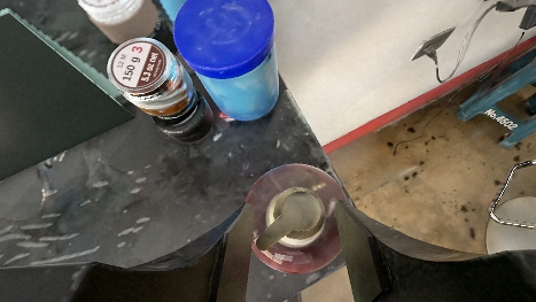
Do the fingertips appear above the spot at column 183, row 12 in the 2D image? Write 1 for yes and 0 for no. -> 0
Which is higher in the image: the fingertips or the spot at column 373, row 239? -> the fingertips
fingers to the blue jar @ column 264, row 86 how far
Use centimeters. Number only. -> 20.1
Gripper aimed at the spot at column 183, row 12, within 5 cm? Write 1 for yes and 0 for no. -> 0
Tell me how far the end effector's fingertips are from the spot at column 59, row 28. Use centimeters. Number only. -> 32.5
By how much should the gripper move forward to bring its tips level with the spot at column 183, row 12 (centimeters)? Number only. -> 22.1
